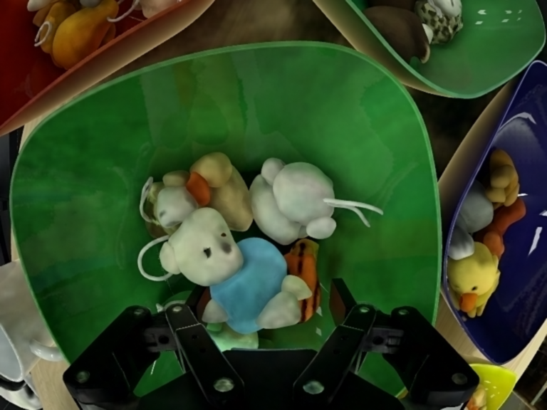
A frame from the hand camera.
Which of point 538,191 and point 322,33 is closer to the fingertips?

point 322,33

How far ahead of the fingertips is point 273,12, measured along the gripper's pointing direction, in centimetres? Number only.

1.9

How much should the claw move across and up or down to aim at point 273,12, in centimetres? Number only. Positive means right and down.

[+0.2, -19.2]

